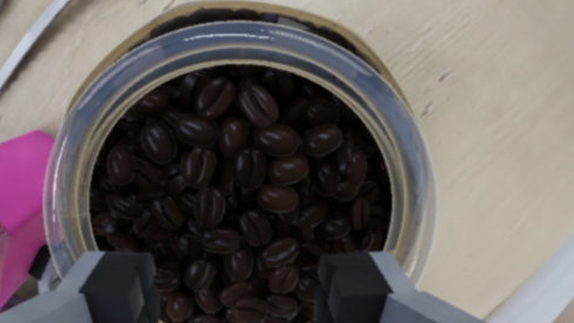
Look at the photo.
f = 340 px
- The coffee bean located at (256, 228) — how much sideways and how much up or down to line up?
- right 0.5 cm / up 0.5 cm
- Work out how far left or right the spot at pixel (185, 130) is from the claw.
- left 1.1 cm
- What's the spacing between the jaw tips and the spot at pixel (228, 88)?
- approx. 4.2 cm
- How far to go forward till I'm level with the coffee bean located at (256, 228)?
- approx. 1.4 cm
